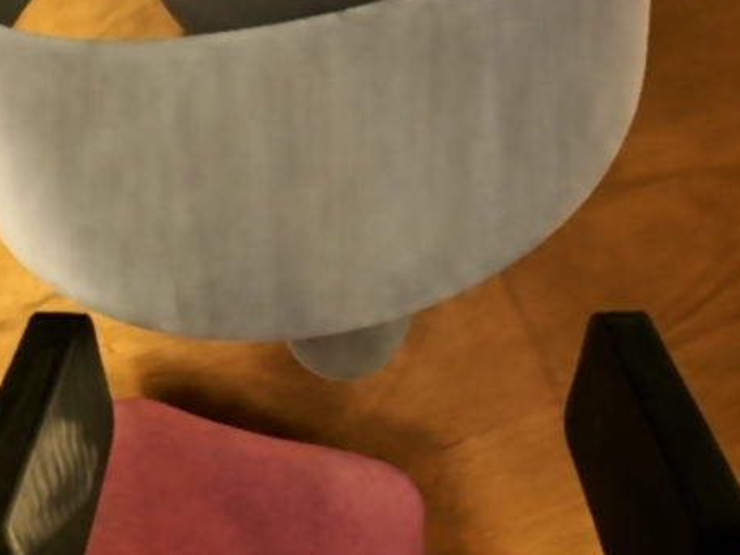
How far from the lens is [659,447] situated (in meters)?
0.071

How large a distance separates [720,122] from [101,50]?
0.432 feet

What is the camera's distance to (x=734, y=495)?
0.065 meters

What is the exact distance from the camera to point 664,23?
133 millimetres

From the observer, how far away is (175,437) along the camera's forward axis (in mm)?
146

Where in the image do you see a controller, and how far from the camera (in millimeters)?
(339,163), 51 millimeters

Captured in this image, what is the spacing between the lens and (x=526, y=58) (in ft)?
0.165

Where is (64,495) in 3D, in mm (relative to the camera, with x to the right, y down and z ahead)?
(-33, 25, 74)

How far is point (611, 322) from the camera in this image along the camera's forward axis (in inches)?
3.37

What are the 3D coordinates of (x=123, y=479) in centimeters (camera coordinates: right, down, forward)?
(-4.6, 3.9, 13.0)

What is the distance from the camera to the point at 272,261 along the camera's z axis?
0.057 m

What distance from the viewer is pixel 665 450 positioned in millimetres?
70
